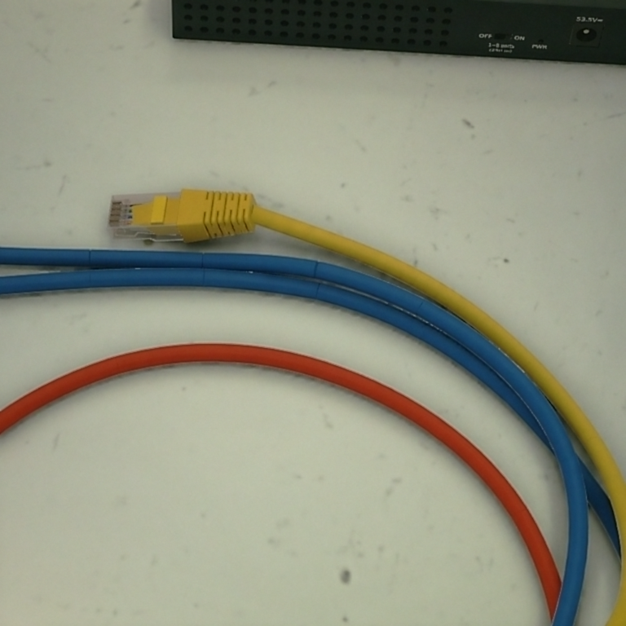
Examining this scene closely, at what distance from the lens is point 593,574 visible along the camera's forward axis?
0.49 metres

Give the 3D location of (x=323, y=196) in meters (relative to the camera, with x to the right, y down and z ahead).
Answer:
(0.003, -0.035, 0.560)

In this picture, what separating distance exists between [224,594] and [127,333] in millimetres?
86

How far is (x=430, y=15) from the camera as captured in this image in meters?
0.58

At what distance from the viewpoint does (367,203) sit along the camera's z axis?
0.56m

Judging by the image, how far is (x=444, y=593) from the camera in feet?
1.60

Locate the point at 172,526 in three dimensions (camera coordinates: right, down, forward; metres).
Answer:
(-0.037, 0.056, 0.495)

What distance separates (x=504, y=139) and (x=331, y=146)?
2.10 inches

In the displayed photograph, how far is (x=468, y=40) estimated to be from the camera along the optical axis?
1.926 ft

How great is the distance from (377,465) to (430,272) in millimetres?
67

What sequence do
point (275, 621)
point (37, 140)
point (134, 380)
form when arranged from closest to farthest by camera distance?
point (275, 621) < point (134, 380) < point (37, 140)

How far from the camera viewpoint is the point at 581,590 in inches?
18.86

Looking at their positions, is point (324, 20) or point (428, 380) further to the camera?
point (324, 20)

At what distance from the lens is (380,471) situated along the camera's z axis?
1.664ft

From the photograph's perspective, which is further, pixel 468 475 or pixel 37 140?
pixel 37 140

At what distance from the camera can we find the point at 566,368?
52.9 cm

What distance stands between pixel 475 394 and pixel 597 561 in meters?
0.06
